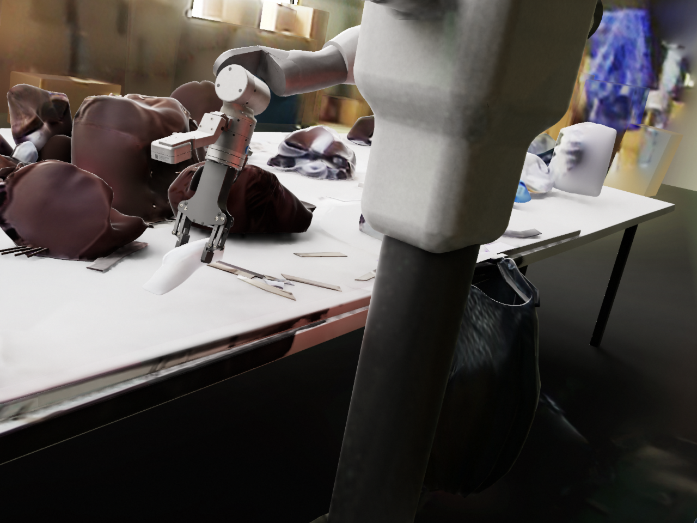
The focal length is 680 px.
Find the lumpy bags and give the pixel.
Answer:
(315, 151)

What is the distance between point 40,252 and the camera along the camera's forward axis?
1065mm

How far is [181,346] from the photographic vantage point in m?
0.87

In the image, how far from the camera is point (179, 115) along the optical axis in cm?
150.2

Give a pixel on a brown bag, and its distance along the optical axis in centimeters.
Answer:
(70, 227), 108.7 centimeters

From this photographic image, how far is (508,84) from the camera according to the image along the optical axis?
28.71 inches

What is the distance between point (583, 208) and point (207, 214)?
1913 mm

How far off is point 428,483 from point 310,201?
0.84 metres

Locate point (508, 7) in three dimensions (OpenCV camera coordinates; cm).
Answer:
(16.3, -25.9, 69.0)

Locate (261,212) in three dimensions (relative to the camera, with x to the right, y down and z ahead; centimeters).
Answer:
(-16.8, -9.5, 131.2)

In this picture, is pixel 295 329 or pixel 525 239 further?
pixel 525 239

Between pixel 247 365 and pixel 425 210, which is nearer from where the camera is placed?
pixel 425 210

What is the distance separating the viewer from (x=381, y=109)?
81.2cm

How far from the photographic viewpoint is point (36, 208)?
109.2 centimetres

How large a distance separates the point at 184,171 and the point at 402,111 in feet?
2.19

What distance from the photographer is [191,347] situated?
871 millimetres

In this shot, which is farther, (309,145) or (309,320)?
(309,145)

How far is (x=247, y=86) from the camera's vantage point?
0.99 meters

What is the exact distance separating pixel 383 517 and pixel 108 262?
1.908 feet
